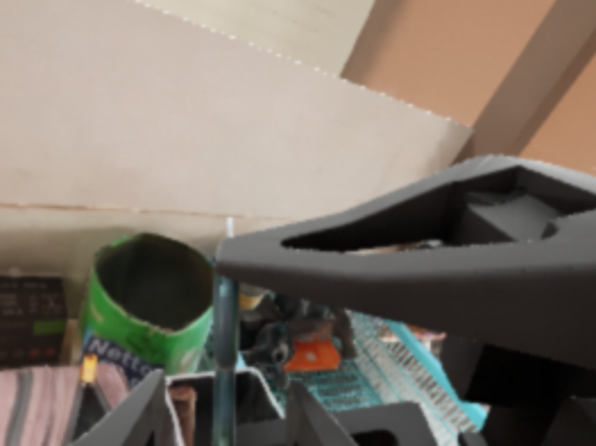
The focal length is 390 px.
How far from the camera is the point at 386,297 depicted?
7.5 centimetres

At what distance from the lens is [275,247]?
89 mm

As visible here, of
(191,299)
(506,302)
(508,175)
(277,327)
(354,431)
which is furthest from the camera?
(277,327)

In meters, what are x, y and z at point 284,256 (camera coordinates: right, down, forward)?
(-0.005, 0.008, 0.084)

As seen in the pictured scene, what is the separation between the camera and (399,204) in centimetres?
10.5

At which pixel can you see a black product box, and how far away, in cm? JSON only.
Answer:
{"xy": [26, 306], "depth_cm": 37.9}

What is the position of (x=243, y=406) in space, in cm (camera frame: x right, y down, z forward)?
(-6.0, 18.5, 37.7)

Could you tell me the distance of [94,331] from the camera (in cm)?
36.3

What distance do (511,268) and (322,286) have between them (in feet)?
0.097

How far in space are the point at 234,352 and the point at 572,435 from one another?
2.71 inches

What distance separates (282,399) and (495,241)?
51.1 centimetres

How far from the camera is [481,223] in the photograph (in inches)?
3.95

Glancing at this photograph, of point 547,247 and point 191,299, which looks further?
point 191,299

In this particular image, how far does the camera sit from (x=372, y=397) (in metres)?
0.633

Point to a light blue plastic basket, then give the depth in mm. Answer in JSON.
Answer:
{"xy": [356, 374], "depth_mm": 664}

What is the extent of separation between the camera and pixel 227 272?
8.4cm

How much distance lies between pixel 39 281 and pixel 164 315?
0.173 m

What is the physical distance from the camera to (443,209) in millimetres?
111
